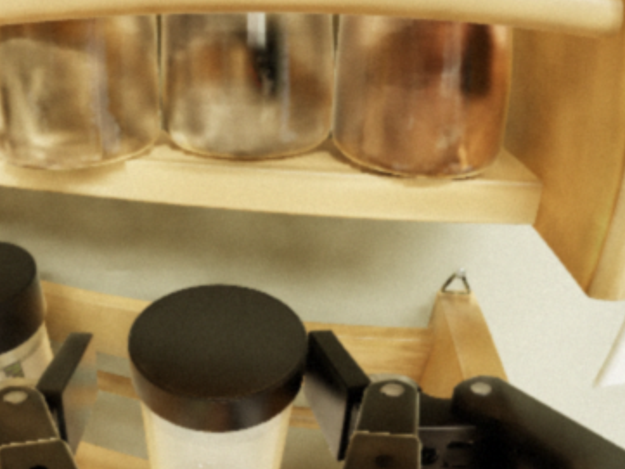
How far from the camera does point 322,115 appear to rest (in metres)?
0.107

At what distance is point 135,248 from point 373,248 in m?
0.095

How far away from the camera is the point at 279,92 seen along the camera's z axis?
95 mm

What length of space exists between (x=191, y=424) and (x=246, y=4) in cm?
9.9

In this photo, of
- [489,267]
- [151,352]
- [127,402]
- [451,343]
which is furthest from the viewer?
[127,402]

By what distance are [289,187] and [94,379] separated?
78mm

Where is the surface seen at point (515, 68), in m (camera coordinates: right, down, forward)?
(0.058, -0.041, 0.116)

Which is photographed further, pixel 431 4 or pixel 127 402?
pixel 127 402

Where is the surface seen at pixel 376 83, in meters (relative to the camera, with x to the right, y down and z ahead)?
(0.014, -0.030, 0.091)

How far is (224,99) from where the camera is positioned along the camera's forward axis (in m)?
0.094

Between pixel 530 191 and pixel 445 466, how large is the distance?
2.48 inches

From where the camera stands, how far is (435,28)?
82 millimetres

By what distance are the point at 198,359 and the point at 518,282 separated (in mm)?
135

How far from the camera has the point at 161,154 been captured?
0.346ft

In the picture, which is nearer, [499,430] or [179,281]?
[499,430]

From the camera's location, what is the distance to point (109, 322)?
0.605ft

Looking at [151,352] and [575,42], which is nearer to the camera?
[575,42]

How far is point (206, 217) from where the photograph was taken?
6.90 inches

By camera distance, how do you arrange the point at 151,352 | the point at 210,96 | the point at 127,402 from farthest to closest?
the point at 127,402
the point at 151,352
the point at 210,96

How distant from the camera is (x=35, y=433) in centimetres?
6.6

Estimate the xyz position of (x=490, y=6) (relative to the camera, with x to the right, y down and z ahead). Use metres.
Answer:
(0.031, -0.034, 0.065)

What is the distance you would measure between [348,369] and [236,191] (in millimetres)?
51

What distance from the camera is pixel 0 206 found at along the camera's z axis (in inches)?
6.97
